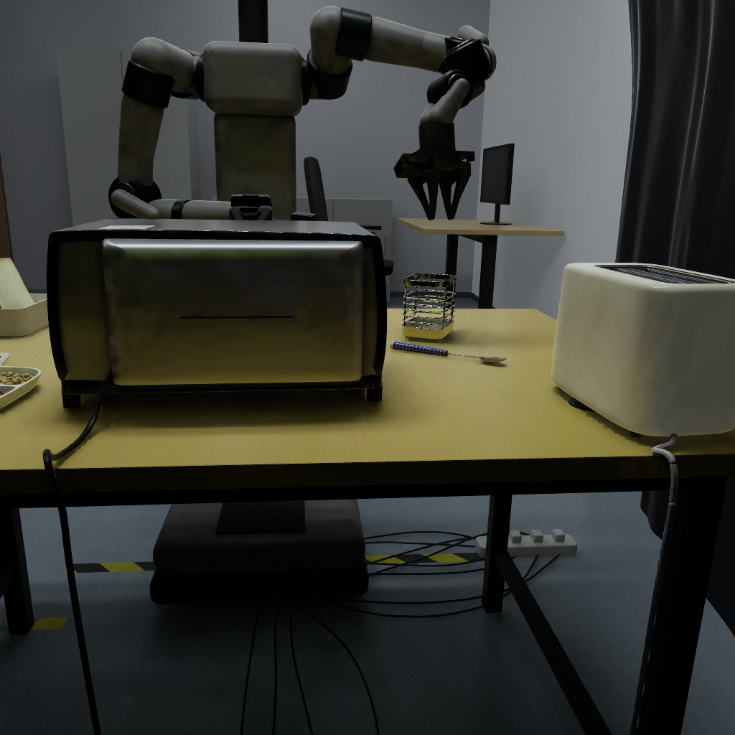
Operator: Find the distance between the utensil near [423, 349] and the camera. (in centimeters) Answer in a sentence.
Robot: The utensil near [423, 349] has a depth from the camera of 102.3 cm.
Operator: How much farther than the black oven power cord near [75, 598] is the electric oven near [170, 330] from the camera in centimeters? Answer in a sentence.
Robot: From the camera, the electric oven near [170, 330] is more distant than the black oven power cord near [75, 598] by 9.9 cm.
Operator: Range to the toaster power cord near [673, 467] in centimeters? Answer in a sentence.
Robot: The image puts the toaster power cord near [673, 467] at a depth of 62.4 cm.
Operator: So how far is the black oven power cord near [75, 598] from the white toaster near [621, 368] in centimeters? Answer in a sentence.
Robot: The distance separating the black oven power cord near [75, 598] and the white toaster near [621, 368] is roughly 58.4 cm.
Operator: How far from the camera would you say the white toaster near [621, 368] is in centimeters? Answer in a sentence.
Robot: Looking through the camera, the white toaster near [621, 368] is about 69.0 cm away.
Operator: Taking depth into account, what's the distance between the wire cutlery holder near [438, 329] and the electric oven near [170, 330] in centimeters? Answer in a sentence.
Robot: The electric oven near [170, 330] lies at a distance from the wire cutlery holder near [438, 329] of about 51.5 cm.
